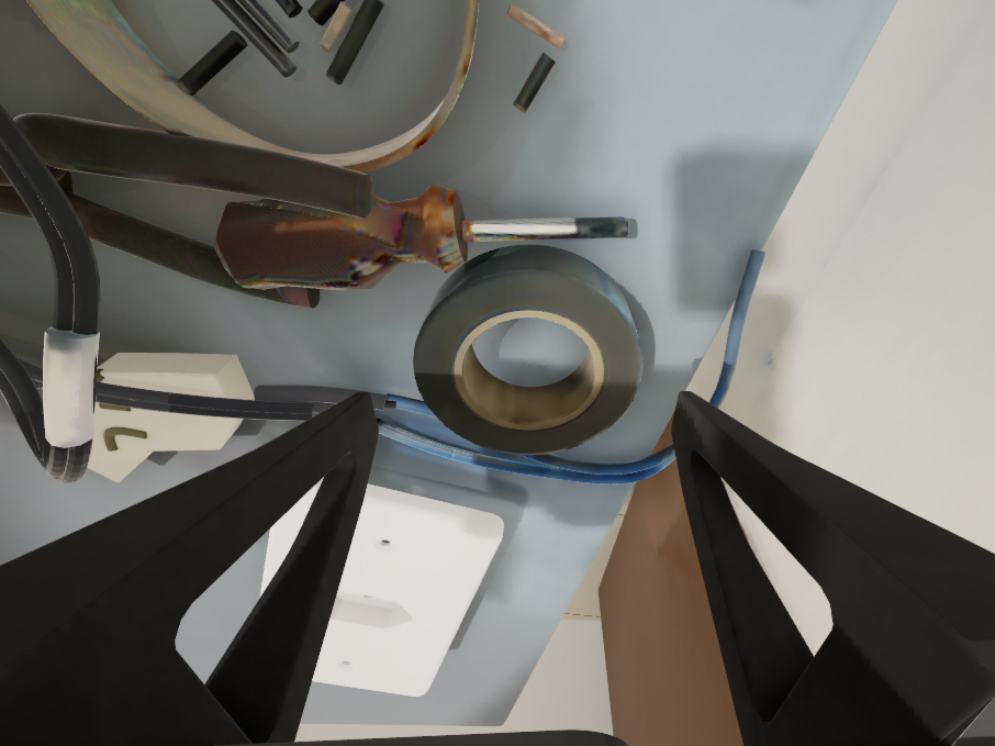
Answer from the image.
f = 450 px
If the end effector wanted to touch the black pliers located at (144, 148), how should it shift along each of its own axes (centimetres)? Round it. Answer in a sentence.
It's 8 centimetres left, 6 centimetres up and 1 centimetre forward in the gripper's frame.

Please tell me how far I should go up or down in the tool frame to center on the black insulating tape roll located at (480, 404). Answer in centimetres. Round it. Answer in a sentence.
Go 1 centimetre down.

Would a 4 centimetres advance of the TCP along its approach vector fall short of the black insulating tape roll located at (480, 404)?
no

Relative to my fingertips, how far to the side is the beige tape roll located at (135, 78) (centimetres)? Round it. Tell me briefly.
Close to 8 centimetres left.

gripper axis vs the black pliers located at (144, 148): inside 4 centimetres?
no

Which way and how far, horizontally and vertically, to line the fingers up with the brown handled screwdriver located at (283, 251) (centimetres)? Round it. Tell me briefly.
5 centimetres left and 4 centimetres up.

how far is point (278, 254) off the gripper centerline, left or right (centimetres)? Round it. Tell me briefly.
Estimate: 5 centimetres left.

